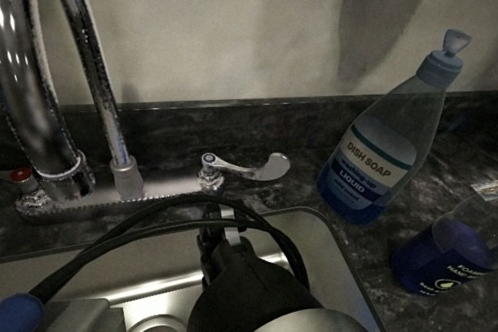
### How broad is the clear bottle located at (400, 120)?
Just about 0.073 metres.

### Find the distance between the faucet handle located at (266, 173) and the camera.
The faucet handle located at (266, 173) sits about 0.332 metres away.

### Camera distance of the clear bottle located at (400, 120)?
I'd estimate 0.273 metres.

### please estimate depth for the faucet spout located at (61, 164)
Looks like 0.118 metres.

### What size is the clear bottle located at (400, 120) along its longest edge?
Approximately 0.230 metres.

